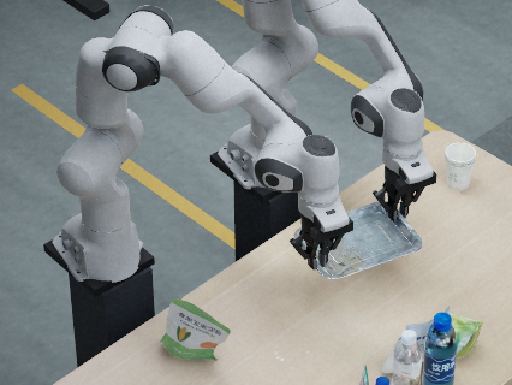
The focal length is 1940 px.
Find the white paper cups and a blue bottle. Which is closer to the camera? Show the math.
White paper cups: pixel (460, 155), depth: about 473.6 cm
Blue bottle: pixel (436, 345), depth: about 412.1 cm
Comparison: 412.1 < 473.6
Closer to the camera: blue bottle
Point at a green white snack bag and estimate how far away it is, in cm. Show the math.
Position in the image: (180, 337)
Endpoints: (167, 321), (216, 346)
Span in the image = sqrt((216 - 167)^2 + (346 - 321)^2) = 55 px
Physical span: about 12.1 cm
Depth = focal length * physical span / span in the image = 1940 * 12.1 / 55 = 426.8 cm
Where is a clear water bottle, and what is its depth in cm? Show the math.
Position in the image: (405, 353)
Endpoints: (393, 362), (421, 362)
Span in the image = 421 - 393 = 28 px
Physical span: about 6.0 cm
Depth = focal length * physical span / span in the image = 1940 * 6.0 / 28 = 415.7 cm
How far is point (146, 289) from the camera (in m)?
4.541
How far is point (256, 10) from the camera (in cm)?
440.0
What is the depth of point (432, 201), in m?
4.704
